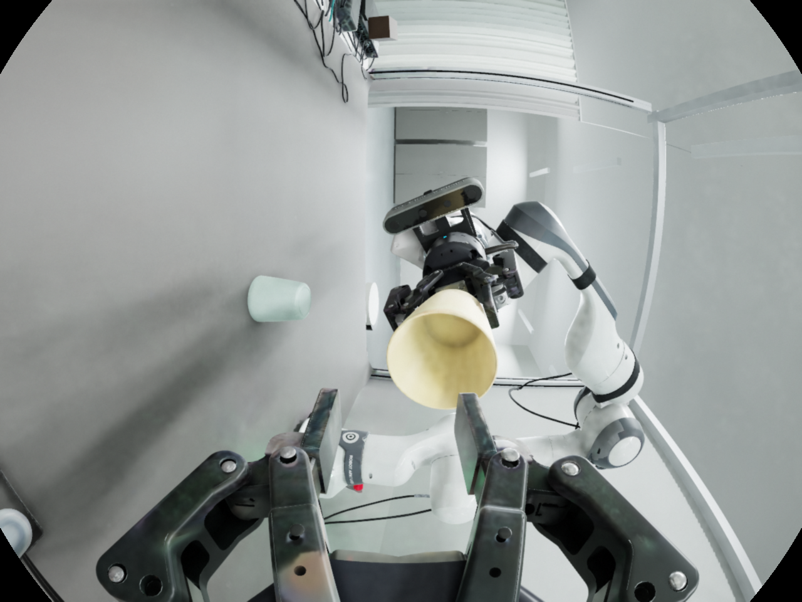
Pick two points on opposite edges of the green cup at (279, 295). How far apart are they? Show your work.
Physical span ≈ 6.7 cm
Edges: (279, 278), (279, 321)
Apparent span = 321 - 278 = 43 px
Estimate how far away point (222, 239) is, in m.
0.374
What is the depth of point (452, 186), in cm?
33.4
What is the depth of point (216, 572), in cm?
29.4
